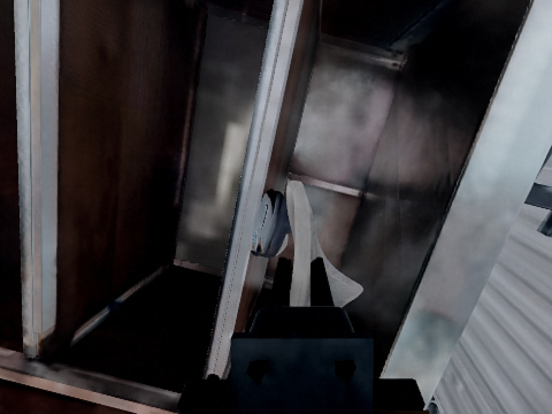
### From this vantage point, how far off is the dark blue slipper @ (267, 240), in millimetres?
I'd say 350 mm.

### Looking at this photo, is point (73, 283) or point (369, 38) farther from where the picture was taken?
That would be point (369, 38).

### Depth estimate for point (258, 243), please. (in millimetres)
356 mm from the camera.

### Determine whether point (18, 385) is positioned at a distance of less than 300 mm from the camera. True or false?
false

